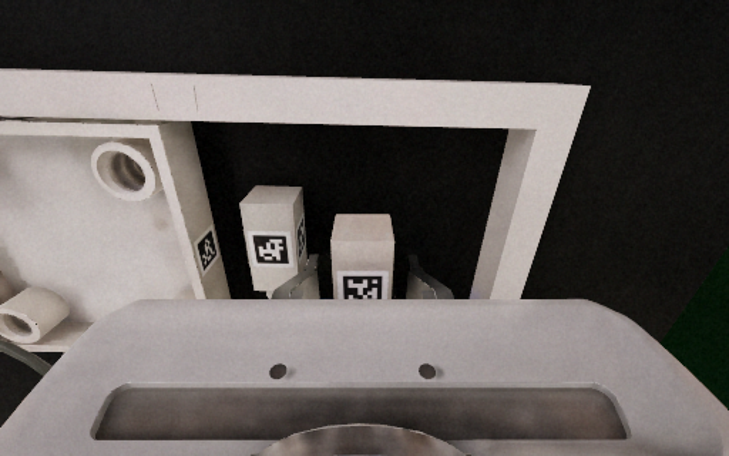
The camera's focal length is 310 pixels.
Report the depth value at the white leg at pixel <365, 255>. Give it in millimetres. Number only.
146

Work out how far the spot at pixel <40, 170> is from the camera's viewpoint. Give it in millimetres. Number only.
184

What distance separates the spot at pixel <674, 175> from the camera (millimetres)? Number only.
195

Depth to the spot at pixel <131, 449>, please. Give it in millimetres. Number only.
74

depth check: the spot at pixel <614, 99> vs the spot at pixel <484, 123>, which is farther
spot at pixel <614, 99>

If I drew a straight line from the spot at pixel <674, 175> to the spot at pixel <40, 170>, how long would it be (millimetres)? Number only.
393

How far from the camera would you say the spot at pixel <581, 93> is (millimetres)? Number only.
145

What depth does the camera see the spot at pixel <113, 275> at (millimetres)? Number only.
220

